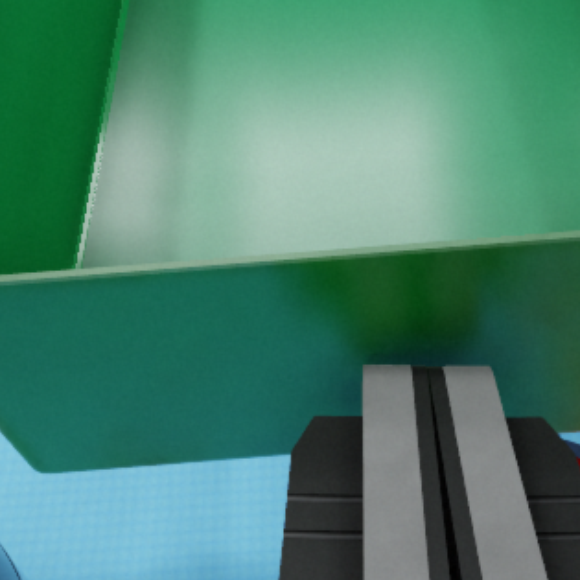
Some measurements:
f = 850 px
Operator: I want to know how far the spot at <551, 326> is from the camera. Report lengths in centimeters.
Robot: 9.1 cm
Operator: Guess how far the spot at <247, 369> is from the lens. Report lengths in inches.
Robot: 3.8 in
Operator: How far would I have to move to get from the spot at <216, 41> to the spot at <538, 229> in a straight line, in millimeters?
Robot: 76 mm
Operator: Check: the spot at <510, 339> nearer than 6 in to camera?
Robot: yep
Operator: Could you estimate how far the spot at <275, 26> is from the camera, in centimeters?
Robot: 16.9 cm
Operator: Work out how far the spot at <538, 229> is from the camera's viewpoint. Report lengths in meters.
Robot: 0.133 m
